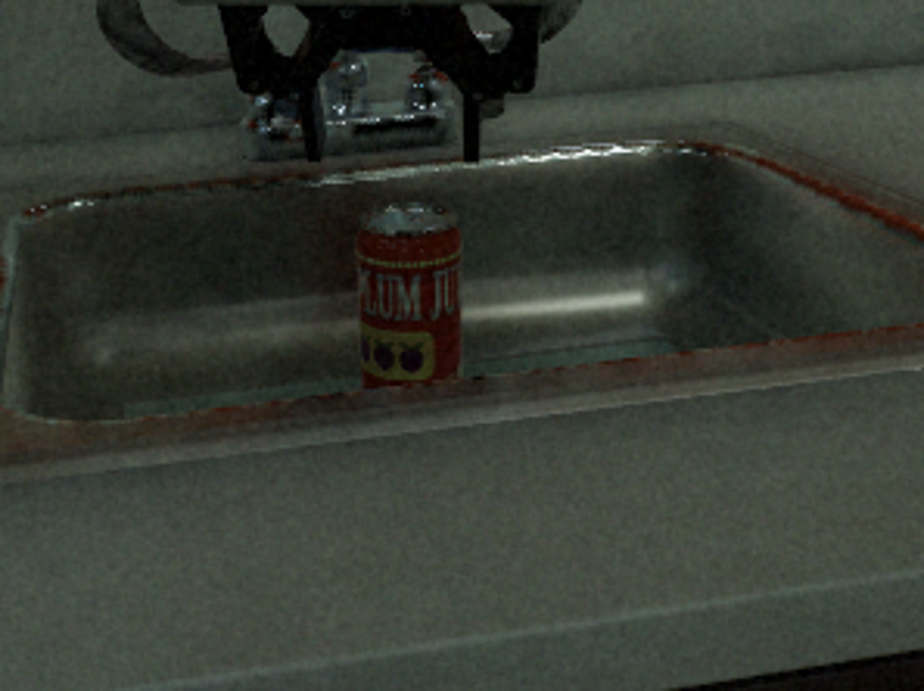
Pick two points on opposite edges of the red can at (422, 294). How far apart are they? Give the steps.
Real size: about 5.4 cm
Edge pixels: (358, 296), (460, 293)
Apparent size = sqrt((460 - 358)^2 + (296 - 293)^2) = 102 px
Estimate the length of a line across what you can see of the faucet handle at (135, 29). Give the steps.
Real size: about 7.5 cm
Edge pixels: (96, 4), (204, 74)
Apparent size = sqrt((204 - 96)^2 + (74 - 4)^2) = 129 px
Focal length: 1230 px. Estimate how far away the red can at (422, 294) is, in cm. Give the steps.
Depth = focal length * real size / apparent size = 1230 * 5.4 / 102 = 65.1 cm
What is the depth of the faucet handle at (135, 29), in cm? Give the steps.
Depth = focal length * real size / apparent size = 1230 * 7.5 / 129 = 71.5 cm
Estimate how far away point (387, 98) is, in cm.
87.3
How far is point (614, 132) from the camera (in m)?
0.772
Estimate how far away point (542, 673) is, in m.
0.309
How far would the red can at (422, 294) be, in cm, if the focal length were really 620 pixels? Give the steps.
Depth = focal length * real size / apparent size = 620 * 5.4 / 102 = 32.8 cm
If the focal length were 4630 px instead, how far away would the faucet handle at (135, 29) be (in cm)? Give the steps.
Depth = focal length * real size / apparent size = 4630 * 7.5 / 129 = 269.2 cm
